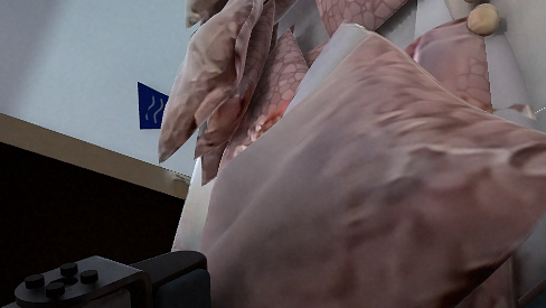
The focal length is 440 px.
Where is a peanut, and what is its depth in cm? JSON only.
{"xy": [476, 20], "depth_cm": 23.6}
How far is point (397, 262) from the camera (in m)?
0.117
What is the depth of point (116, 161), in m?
1.193
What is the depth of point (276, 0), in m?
0.577
